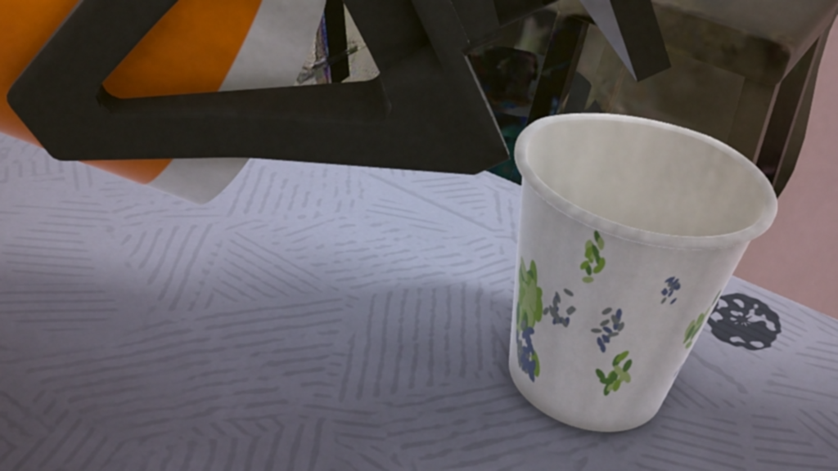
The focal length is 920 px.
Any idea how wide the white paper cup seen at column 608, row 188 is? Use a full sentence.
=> The white paper cup seen at column 608, row 188 measures 61 mm across.
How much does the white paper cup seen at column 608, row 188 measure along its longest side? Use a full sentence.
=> The maximum extent of the white paper cup seen at column 608, row 188 is roughly 96 mm.
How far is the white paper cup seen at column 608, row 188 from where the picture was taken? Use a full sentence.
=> Along the camera's viewing axis, the white paper cup seen at column 608, row 188 is 302 mm out.
